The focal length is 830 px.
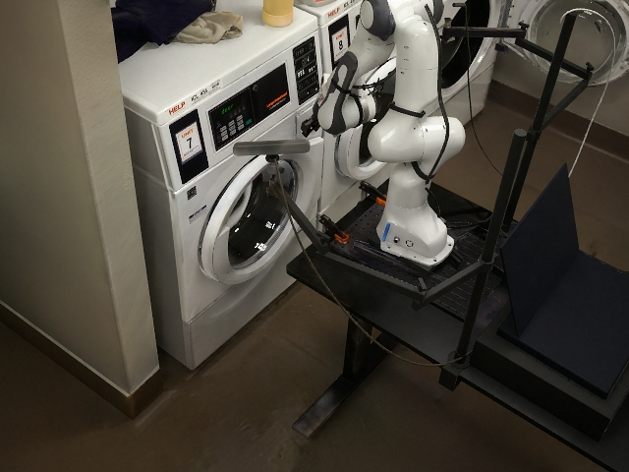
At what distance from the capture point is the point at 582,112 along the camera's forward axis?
3.973 m

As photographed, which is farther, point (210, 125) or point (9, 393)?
point (9, 393)

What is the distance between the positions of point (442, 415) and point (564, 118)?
5.981 ft

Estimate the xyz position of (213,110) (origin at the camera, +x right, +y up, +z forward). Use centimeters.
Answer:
(-28.5, 35.4, 235.7)

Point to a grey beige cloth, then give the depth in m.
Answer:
(222,28), 2.465 m

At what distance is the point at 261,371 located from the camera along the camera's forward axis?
9.860ft

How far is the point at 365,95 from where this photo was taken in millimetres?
2390

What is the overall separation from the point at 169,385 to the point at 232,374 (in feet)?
0.738

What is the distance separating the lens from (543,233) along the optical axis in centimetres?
209.2

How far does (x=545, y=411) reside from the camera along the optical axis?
203.0cm

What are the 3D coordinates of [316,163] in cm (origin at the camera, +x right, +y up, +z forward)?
(0.8, 24.8, 286.4)

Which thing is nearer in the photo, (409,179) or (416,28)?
(416,28)

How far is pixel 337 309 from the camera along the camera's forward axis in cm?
323.1

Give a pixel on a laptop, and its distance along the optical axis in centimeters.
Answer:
(588, 320), 209.6 centimeters

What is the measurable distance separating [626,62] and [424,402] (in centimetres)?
176.6

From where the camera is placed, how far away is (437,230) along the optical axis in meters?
2.302

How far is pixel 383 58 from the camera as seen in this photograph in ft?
7.363

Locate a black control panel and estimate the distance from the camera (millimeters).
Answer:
(276, 93), 2549 millimeters

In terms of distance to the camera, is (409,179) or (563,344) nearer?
(563,344)

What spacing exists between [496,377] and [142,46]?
53.58 inches
